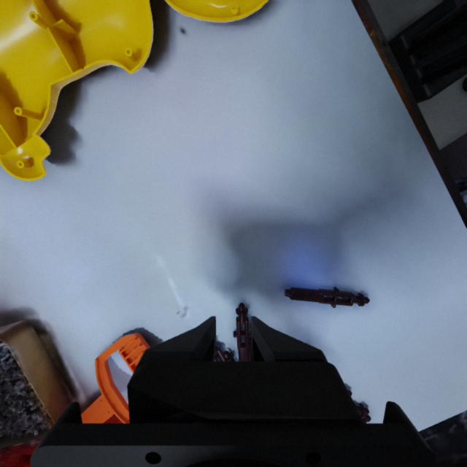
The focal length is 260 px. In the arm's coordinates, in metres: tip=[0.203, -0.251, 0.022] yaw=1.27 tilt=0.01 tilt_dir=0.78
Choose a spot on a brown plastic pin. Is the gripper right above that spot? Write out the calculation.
Brown plastic pin: at (241, 350)
Spot straight below the gripper: (233, 299)
Offset right in the picture: about 0.007 m
Offset up in the picture: about -0.041 m
Picture right, in the arm's axes = (cos(yaw), sin(yaw)) = (cos(1.27), sin(1.27)) = (0.296, 0.955)
Picture up, in the arm's axes = (-sin(yaw), cos(yaw)) = (-0.955, 0.296)
Move = offset right * picture right + offset up * picture up = 0.007 * (0.296, 0.955) + (-0.041) * (-0.955, 0.296) = (0.041, -0.005) m
Goal = tip + move = (0.203, -0.251) + (0.041, -0.005) = (0.244, -0.256) m
Distance to move = sqrt(0.041^2 + (-0.005)^2) = 0.041 m
Lined up (within 0.02 m)? 0.041 >= 0.02, so no
